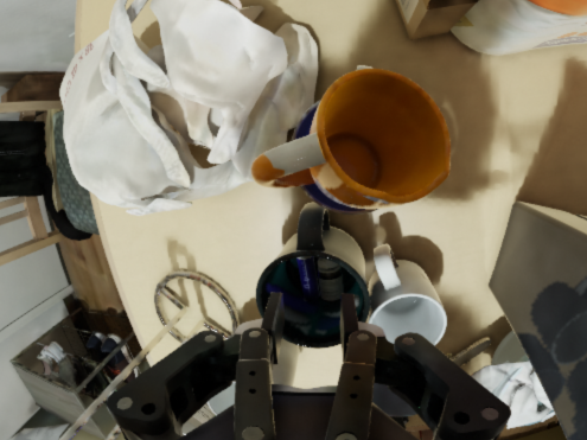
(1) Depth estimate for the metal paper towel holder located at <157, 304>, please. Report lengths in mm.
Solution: 420 millimetres
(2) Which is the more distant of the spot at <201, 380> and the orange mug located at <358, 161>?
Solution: The orange mug located at <358, 161>
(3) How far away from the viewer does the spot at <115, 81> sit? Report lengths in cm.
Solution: 19.8 centimetres
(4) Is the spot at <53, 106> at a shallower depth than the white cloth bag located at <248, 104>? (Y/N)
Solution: N
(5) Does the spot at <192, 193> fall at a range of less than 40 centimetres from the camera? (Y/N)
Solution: Y
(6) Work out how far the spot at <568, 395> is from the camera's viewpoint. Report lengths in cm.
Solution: 13.3 centimetres
